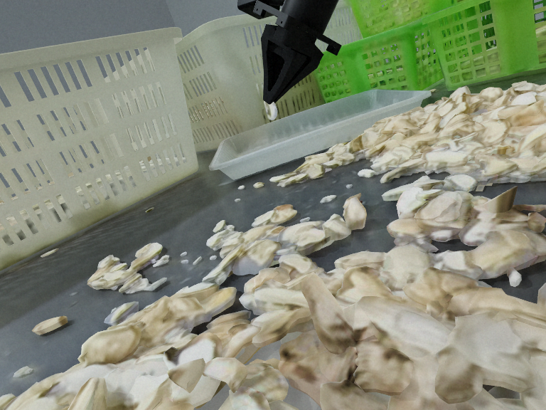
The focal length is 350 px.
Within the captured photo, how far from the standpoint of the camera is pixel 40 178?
375mm

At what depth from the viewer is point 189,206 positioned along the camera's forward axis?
37.2 centimetres

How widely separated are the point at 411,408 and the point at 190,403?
0.064m

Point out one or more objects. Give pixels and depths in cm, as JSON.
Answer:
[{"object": "green basket", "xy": [523, 49], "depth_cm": 40.5}, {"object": "clear plastic tray", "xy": [236, 160], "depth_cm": 38.4}]

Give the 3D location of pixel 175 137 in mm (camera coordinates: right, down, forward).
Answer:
(-133, -92, 480)

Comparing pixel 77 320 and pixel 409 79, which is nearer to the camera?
pixel 77 320

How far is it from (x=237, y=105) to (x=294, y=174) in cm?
26.3

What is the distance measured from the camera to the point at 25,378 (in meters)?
0.179

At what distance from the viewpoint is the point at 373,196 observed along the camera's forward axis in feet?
0.791

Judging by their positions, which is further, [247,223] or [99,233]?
[99,233]

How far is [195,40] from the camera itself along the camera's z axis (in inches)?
20.85

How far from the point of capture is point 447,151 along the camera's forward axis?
0.242 m

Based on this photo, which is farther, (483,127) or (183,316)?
(483,127)

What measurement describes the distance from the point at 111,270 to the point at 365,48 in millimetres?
467

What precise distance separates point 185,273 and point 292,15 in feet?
1.029

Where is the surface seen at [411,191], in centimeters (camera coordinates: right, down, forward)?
(8.0, -0.8, 19.6)

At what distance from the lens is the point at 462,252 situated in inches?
5.59

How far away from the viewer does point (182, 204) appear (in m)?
0.390
